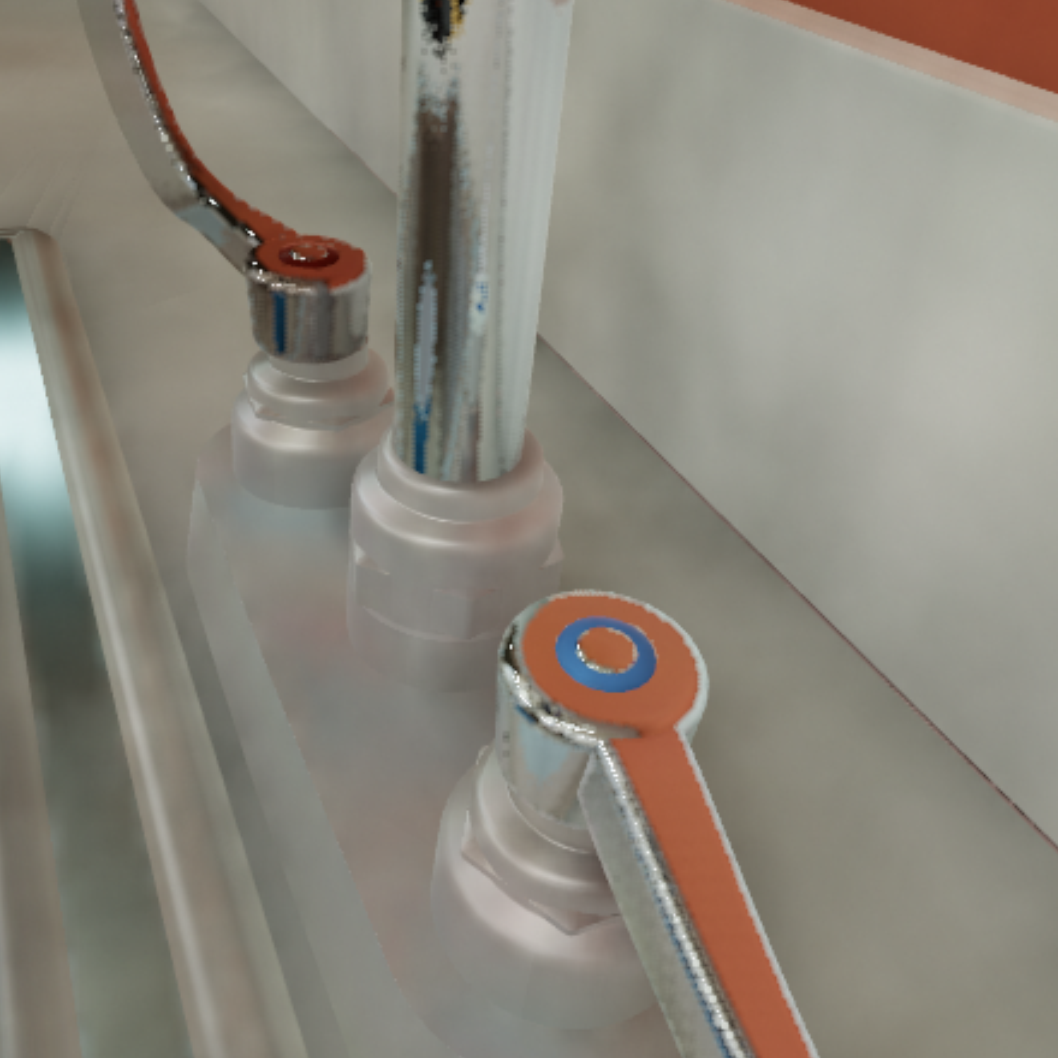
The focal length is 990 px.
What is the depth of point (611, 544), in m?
0.222
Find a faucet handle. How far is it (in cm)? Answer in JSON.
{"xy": [580, 688], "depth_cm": 9.3}
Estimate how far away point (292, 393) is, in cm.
17.2
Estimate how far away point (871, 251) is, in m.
0.178
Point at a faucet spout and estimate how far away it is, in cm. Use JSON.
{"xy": [477, 253], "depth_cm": 11.3}
